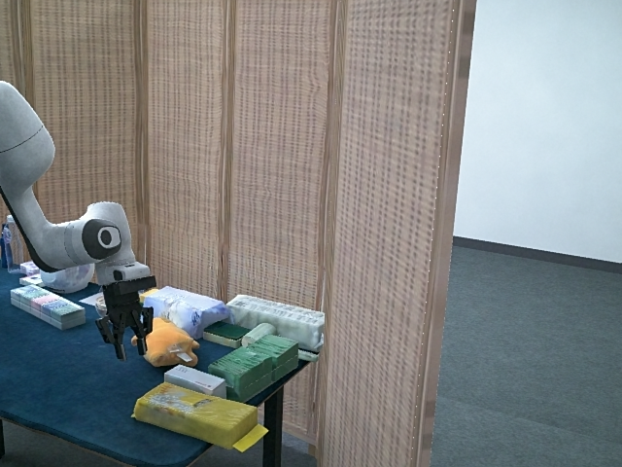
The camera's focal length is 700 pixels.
Prompt: distance from the translucent bottle near [11, 246] to point [185, 381]?
Response: Around 1.07 metres

Prompt: Could you estimate how far the translucent bottle near [11, 246] is from the camera?
Response: Around 2.30 metres

Prompt: I'd like to know which is nearer the camera: the yellow package near [217, 414] or point [122, 372].
Response: The yellow package near [217, 414]

Prompt: Using depth, how far is the green rectangular package near [244, 398] from the yellow package near [217, 414]?
Response: Around 0.15 metres

Prompt: what depth is the green rectangular package near [244, 398] at
Response: Around 1.57 metres

Prompt: Which is the more faraway one, the green packets near [284, 349] or point [31, 282]?
Response: Point [31, 282]

